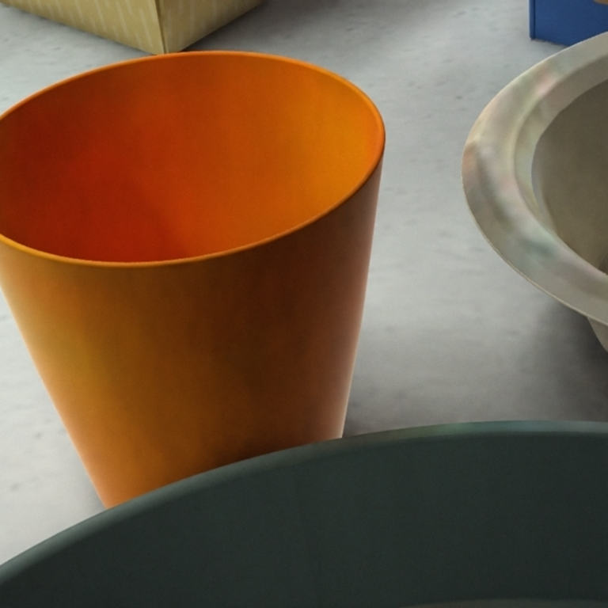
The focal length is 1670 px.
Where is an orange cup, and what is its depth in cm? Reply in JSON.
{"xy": [161, 302], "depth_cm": 28.4}
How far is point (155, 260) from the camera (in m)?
0.36
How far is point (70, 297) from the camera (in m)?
0.29
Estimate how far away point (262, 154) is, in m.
0.35
